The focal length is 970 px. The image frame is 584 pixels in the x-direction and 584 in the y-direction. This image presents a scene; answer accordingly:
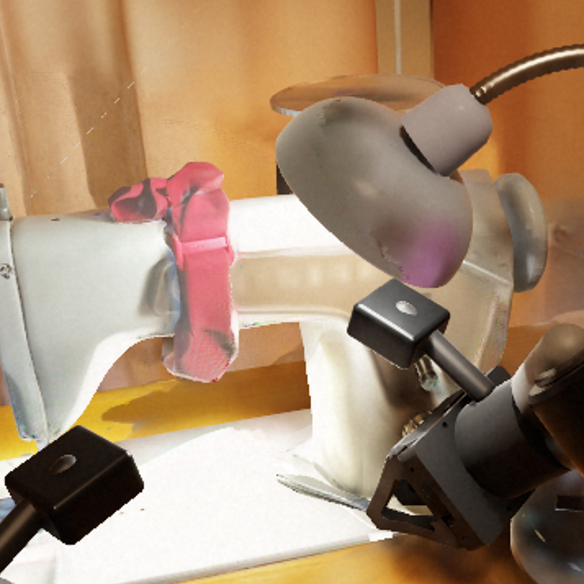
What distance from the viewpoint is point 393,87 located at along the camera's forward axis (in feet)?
2.171

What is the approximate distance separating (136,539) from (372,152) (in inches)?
11.69

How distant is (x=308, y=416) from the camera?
2.418 feet

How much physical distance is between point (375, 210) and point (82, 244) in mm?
195

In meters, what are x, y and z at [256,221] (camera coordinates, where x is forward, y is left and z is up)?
(0.577, 0.021, 0.041)

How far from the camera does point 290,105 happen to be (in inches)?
25.06

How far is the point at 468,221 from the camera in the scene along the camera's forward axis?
0.469 m

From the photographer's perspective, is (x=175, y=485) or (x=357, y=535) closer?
(x=357, y=535)

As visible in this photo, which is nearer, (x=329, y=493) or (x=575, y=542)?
(x=575, y=542)

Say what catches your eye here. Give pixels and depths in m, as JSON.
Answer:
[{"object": "metal tweezers", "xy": [326, 493], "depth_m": 0.622}, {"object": "round shallow dish", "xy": [406, 94], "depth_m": 0.643}]

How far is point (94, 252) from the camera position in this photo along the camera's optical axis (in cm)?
55.6

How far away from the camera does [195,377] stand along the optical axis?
57.7 cm

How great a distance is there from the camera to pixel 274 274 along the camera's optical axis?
1.864ft

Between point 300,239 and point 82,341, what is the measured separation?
13.9 cm

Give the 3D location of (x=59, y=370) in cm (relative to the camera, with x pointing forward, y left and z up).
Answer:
(57.3, 13.5, -4.6)

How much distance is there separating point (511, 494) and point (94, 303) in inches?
10.08

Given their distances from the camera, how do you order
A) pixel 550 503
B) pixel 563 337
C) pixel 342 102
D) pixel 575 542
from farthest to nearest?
pixel 550 503
pixel 575 542
pixel 342 102
pixel 563 337

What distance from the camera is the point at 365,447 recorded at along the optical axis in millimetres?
616
